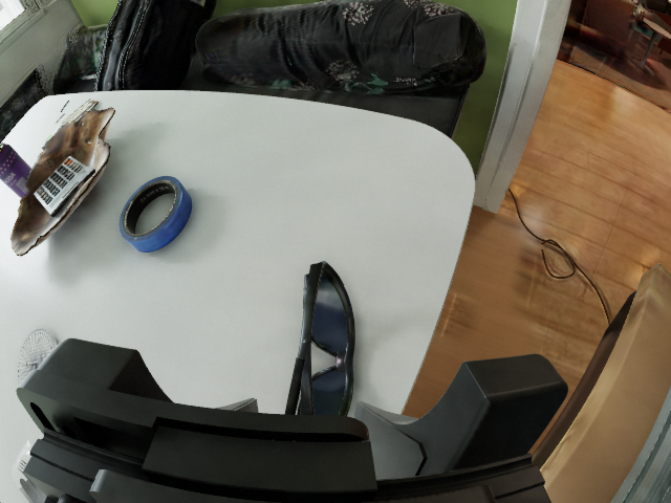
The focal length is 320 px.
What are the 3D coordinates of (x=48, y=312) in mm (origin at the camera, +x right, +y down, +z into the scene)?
(-388, 83, 313)

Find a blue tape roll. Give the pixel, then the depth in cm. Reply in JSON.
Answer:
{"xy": [141, 196], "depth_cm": 35.6}

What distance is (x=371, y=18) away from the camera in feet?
2.050

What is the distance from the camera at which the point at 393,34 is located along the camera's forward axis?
0.622 metres

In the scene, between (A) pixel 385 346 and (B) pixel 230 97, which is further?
(B) pixel 230 97

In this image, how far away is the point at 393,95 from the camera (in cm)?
74.2

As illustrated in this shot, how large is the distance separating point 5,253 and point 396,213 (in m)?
0.698

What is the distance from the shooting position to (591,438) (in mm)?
170

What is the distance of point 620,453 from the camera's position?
0.510ft

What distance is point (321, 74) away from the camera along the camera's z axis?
78.1cm

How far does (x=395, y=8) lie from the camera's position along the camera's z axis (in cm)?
59.2

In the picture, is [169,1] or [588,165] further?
[588,165]

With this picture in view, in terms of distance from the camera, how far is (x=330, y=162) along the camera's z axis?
1.179 ft

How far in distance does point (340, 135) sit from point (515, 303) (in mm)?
894

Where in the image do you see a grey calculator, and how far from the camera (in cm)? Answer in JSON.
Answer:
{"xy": [64, 191], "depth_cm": 37.4}

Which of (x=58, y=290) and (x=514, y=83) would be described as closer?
(x=58, y=290)

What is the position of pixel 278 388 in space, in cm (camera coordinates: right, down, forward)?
(-4.7, 11.2, 24.8)

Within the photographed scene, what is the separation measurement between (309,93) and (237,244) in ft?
2.036

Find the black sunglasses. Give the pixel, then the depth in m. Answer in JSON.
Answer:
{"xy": [319, 392], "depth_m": 0.239}

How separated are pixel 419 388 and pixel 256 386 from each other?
0.771 meters

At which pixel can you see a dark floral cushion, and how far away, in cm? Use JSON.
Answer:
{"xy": [294, 53], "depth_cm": 76.1}
